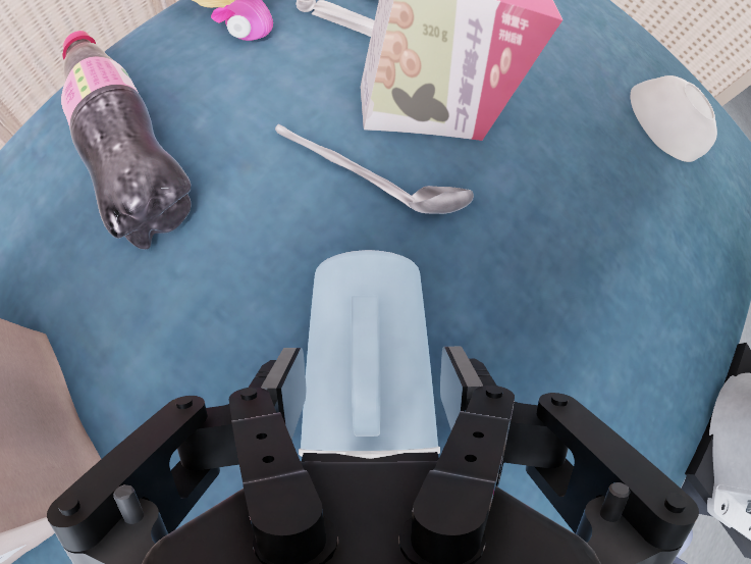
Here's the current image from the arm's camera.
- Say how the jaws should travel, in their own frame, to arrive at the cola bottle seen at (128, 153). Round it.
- It needs 0.16 meters to the left, 0.10 meters up and 0.10 meters forward.
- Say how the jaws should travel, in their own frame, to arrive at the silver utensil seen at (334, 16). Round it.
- It needs 0.04 meters to the left, 0.25 meters up and 0.27 meters forward.
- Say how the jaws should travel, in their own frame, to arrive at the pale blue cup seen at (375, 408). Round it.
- It needs 0.00 meters to the right, 0.02 meters down and 0.01 meters forward.
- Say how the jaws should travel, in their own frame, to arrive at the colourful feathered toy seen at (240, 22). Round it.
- It needs 0.12 meters to the left, 0.24 meters up and 0.22 meters forward.
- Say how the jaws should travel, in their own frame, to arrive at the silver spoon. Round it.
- It needs 0.04 meters to the right, 0.06 meters up and 0.15 meters forward.
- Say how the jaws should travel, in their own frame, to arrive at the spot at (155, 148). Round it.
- It needs 0.15 meters to the left, 0.11 meters up and 0.12 meters forward.
